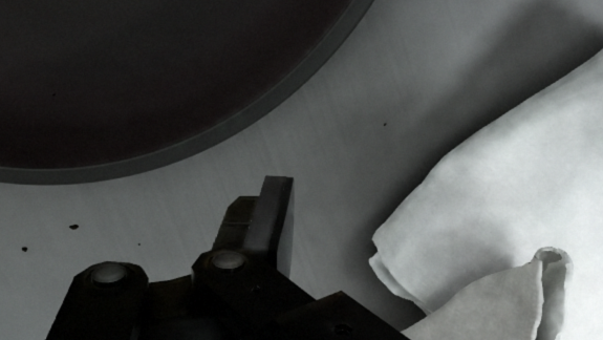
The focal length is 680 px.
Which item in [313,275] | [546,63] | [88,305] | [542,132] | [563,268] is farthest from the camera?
[313,275]

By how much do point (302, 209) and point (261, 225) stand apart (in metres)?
0.20

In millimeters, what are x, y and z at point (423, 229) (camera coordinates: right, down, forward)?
(55, 27, 305)

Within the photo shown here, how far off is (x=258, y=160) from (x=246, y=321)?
0.23m

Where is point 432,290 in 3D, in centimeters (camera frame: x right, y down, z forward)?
(6.0, 5.5, 30.9)

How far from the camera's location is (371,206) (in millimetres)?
331

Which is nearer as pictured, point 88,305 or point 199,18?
point 88,305

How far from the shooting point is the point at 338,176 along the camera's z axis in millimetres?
328

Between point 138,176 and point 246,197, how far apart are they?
19.5 cm

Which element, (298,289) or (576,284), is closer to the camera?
(298,289)

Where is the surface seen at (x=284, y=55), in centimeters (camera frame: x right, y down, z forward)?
(-0.7, -4.8, 28.0)

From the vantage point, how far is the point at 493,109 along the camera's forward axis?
317 millimetres

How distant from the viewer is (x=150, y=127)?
29.4cm

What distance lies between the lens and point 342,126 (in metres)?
0.32

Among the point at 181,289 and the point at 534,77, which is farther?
the point at 534,77

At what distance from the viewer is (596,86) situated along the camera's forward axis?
0.902ft

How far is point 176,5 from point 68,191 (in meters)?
0.11

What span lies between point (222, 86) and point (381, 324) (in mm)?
216

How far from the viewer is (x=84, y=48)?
316 millimetres

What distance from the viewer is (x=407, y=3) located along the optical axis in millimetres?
307

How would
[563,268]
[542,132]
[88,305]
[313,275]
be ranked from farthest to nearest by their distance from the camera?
[313,275] → [542,132] → [563,268] → [88,305]

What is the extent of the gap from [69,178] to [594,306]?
243 mm

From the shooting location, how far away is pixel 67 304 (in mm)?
103
